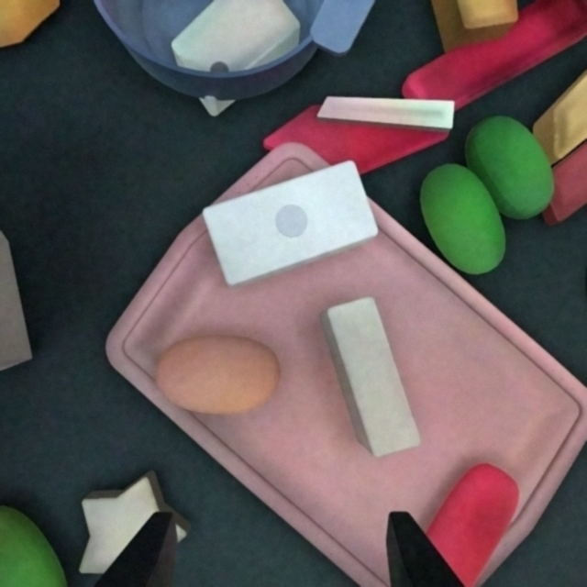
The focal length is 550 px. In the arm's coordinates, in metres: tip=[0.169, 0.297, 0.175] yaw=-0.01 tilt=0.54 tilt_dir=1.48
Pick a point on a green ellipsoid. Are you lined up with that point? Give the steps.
Green ellipsoid: at (460, 218)
Where the gripper would land: (273, 421)
Offset right in the image ≈ 0.092 m
Offset up in the image ≈ 0.101 m
Image right, in the arm's axes = (cos(yaw), sin(yaw)) = (cos(-0.01), sin(-0.01)) = (1.000, -0.010)
Image up, in the arm's axes = (-sin(yaw), cos(yaw)) = (0.010, 1.000)
Move = offset right × image right + offset up × image up = 0.092 × (1.000, -0.010) + 0.101 × (0.010, 1.000) = (0.093, 0.100) m
Goal = tip + move = (0.169, 0.297) + (0.093, 0.100) = (0.262, 0.397) m
Distance to move = √(0.093² + 0.100²) = 0.137 m
Lined up (within 0.02 m)? 0.137 ≥ 0.02, so no
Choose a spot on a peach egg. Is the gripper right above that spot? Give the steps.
Peach egg: at (182, 376)
Where the gripper would land: (273, 421)
Offset right in the image ≈ -0.041 m
Offset up in the image ≈ 0.025 m
Image right, in the arm's axes = (cos(yaw), sin(yaw)) = (cos(-0.01), sin(-0.01)) = (1.000, -0.010)
Image up, in the arm's axes = (-sin(yaw), cos(yaw)) = (0.010, 1.000)
Move = offset right × image right + offset up × image up = -0.041 × (1.000, -0.010) + 0.025 × (0.010, 1.000) = (-0.041, 0.025) m
Goal = tip + move = (0.169, 0.297) + (-0.041, 0.025) = (0.128, 0.322) m
Distance to move = √((-0.041)² + 0.025²) = 0.048 m
Lined up (within 0.02 m)? 0.048 ≥ 0.02, so no
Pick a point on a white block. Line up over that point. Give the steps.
White block: at (294, 228)
Where the gripper would land: (273, 421)
Offset right in the image ≈ 0.010 m
Offset up in the image ≈ 0.094 m
Image right, in the arm's axes = (cos(yaw), sin(yaw)) = (cos(-0.01), sin(-0.01)) = (1.000, -0.010)
Image up, in the arm's axes = (-sin(yaw), cos(yaw)) = (0.010, 1.000)
Move = offset right × image right + offset up × image up = 0.010 × (1.000, -0.010) + 0.094 × (0.010, 1.000) = (0.011, 0.094) m
Goal = tip + move = (0.169, 0.297) + (0.011, 0.094) = (0.180, 0.391) m
Distance to move = √(0.011² + 0.094²) = 0.095 m
Lined up to begin with (within 0.02 m)? 0.095 ≥ 0.02, so no
